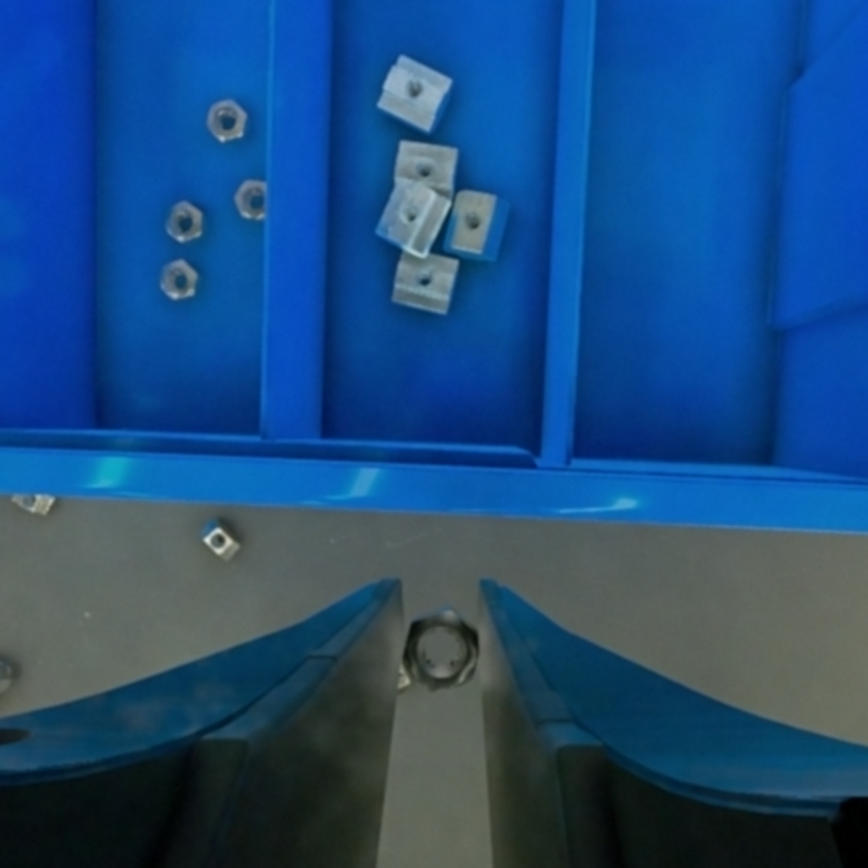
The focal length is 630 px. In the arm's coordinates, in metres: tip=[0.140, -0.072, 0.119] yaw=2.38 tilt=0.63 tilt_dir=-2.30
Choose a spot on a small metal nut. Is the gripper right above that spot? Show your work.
Small metal nut: at (201, 229)
Where the gripper would land: (461, 493)
Gap right in the picture: about -0.091 m
Gap up in the picture: about 0.093 m
Picture right, in the arm's axes = (cos(yaw), sin(yaw)) = (cos(2.38), sin(2.38)) = (-0.724, 0.690)
Picture up, in the arm's axes = (-sin(yaw), cos(yaw)) = (-0.690, -0.724)
Move = gap right * picture right + gap up * picture up = -0.091 * (-0.724, 0.690) + 0.093 * (-0.690, -0.724) = (0.002, -0.130) m
Goal = tip + move = (0.140, -0.072) + (0.002, -0.130) = (0.142, -0.202) m
Distance to move = sqrt(0.002^2 + (-0.130)^2) = 0.130 m
Lined up (within 0.02 m)? 0.130 >= 0.02, so no
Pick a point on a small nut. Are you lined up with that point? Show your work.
Small nut: at (413, 297)
Where the gripper would land: (461, 493)
Gap right in the picture: about -0.017 m
Gap up in the picture: about 0.070 m
Picture right, in the arm's axes = (cos(yaw), sin(yaw)) = (cos(2.38), sin(2.38)) = (-0.724, 0.690)
Picture up, in the arm's axes = (-sin(yaw), cos(yaw)) = (-0.690, -0.724)
Move = gap right * picture right + gap up * picture up = -0.017 * (-0.724, 0.690) + 0.070 * (-0.690, -0.724) = (-0.036, -0.062) m
Goal = tip + move = (0.140, -0.072) + (-0.036, -0.062) = (0.104, -0.134) m
Distance to move = sqrt((-0.036)^2 + (-0.062)^2) = 0.072 m
Lined up (within 0.02 m)? 0.072 >= 0.02, so no
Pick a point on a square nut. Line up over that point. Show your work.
Square nut: at (397, 215)
Where the gripper would land: (461, 493)
Gap right in the picture: about -0.021 m
Gap up in the picture: about 0.093 m
Picture right, in the arm's axes = (cos(yaw), sin(yaw)) = (cos(2.38), sin(2.38)) = (-0.724, 0.690)
Picture up, in the arm's axes = (-sin(yaw), cos(yaw)) = (-0.690, -0.724)
Move = gap right * picture right + gap up * picture up = -0.021 * (-0.724, 0.690) + 0.093 * (-0.690, -0.724) = (-0.049, -0.082) m
Goal = tip + move = (0.140, -0.072) + (-0.049, -0.082) = (0.091, -0.154) m
Distance to move = sqrt((-0.049)^2 + (-0.082)^2) = 0.096 m
Lined up before the move (within 0.02 m)? 0.096 >= 0.02, so no
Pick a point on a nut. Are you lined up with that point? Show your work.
Nut: at (429, 93)
Where the gripper would land: (461, 493)
Gap right in the picture: about -0.011 m
Gap up in the picture: about 0.136 m
Picture right, in the arm's axes = (cos(yaw), sin(yaw)) = (cos(2.38), sin(2.38)) = (-0.724, 0.690)
Picture up, in the arm's axes = (-sin(yaw), cos(yaw)) = (-0.690, -0.724)
Move = gap right * picture right + gap up * picture up = -0.011 * (-0.724, 0.690) + 0.136 * (-0.690, -0.724) = (-0.086, -0.106) m
Goal = tip + move = (0.140, -0.072) + (-0.086, -0.106) = (0.054, -0.178) m
Distance to move = sqrt((-0.086)^2 + (-0.106)^2) = 0.136 m
Lined up (within 0.02 m)? 0.136 >= 0.02, so no
